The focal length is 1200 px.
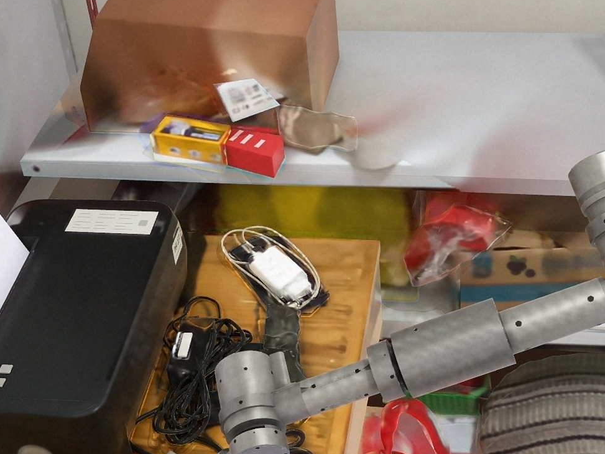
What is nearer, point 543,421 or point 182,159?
point 182,159

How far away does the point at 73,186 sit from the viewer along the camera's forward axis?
207.3 centimetres

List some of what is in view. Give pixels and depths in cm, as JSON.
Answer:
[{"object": "black power adapter", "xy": [199, 346], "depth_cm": 143.4}, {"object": "black printer", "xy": [59, 386], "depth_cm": 128.9}, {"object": "white charger", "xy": [287, 280], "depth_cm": 153.3}, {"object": "small red box", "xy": [264, 147], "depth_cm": 161.7}]

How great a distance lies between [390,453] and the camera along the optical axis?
5.583ft

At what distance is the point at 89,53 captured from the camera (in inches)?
65.78

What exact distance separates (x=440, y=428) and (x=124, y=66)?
0.683m

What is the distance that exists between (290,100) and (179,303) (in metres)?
0.324

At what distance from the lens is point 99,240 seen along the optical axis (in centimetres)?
149.3

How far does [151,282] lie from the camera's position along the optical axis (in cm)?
143.2

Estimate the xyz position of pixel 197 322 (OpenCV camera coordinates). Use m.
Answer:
(-0.129, 0.117, 1.470)

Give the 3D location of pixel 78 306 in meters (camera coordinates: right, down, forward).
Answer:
(-0.261, 0.093, 1.394)

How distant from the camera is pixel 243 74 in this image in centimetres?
164.6

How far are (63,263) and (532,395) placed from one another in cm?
76.4

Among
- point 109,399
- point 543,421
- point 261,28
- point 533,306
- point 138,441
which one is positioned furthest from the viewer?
point 543,421

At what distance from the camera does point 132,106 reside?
1713mm

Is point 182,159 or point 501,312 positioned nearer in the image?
point 501,312

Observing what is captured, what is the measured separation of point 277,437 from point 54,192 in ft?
3.522

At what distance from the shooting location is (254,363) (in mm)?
1061
